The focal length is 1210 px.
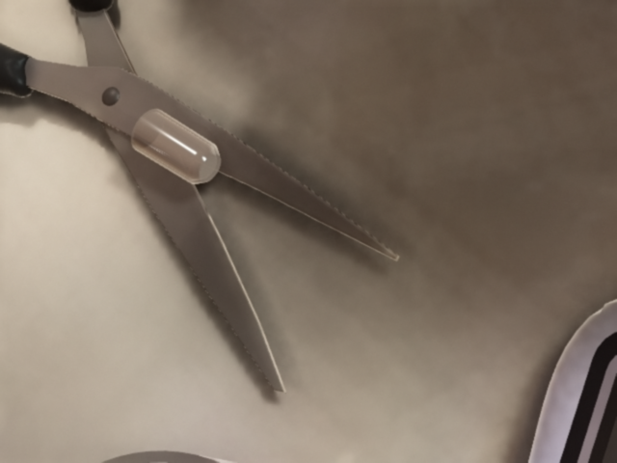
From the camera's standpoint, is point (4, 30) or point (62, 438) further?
point (4, 30)

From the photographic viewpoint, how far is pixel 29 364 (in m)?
0.31

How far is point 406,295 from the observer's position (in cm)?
27.7

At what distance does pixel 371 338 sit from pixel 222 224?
50mm

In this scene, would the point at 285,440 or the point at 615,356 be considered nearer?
the point at 615,356

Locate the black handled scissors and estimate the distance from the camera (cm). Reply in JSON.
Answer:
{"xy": [112, 98], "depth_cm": 31.2}

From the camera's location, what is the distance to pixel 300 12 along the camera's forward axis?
0.31 meters

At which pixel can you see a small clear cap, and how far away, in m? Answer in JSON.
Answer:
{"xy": [177, 150], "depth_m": 0.288}

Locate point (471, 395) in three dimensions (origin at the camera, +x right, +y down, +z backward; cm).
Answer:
(3.6, 3.6, -26.5)

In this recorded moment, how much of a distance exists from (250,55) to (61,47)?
58 millimetres

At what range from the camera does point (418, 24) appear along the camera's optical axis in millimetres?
293

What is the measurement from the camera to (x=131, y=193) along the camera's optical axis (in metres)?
0.31

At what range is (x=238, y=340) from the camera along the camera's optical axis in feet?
0.95

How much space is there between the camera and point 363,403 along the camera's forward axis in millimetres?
274

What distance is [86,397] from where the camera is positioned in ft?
0.99

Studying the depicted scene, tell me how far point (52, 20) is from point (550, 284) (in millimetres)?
159

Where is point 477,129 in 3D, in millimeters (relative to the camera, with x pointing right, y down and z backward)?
(39, -23, -280)

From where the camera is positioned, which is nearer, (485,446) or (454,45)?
(485,446)

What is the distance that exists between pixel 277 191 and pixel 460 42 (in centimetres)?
5.6
